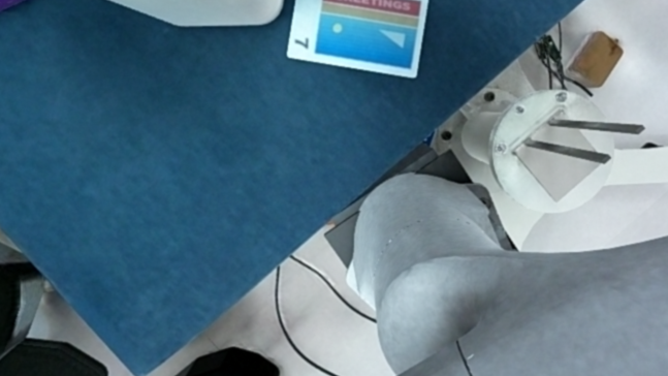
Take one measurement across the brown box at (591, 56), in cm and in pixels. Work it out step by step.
True span ≈ 10.4 cm
Edge pixels: (578, 47), (612, 70)
Apparent span = √((612 − 578)² + (70 − 47)²) = 41 px
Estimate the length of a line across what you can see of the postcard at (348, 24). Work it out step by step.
True span ≈ 14.2 cm
Edge pixels: (293, 15), (422, 36)
Apparent span = √((422 − 293)² + (36 − 15)²) = 131 px
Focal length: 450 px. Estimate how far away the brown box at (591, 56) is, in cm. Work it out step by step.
Distance from the camera = focal length × true span ÷ apparent span = 450 × 10.4 ÷ 41 = 114.1 cm
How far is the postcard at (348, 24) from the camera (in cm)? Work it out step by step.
Distance from the camera = focal length × true span ÷ apparent span = 450 × 14.2 ÷ 131 = 48.8 cm
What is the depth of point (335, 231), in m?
0.50
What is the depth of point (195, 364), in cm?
118.3
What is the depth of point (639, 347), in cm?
14.5
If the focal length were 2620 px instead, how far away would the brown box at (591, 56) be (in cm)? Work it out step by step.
Distance from the camera = focal length × true span ÷ apparent span = 2620 × 10.4 ÷ 41 = 664.6 cm
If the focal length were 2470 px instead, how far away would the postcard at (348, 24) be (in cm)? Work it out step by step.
Distance from the camera = focal length × true span ÷ apparent span = 2470 × 14.2 ÷ 131 = 267.7 cm
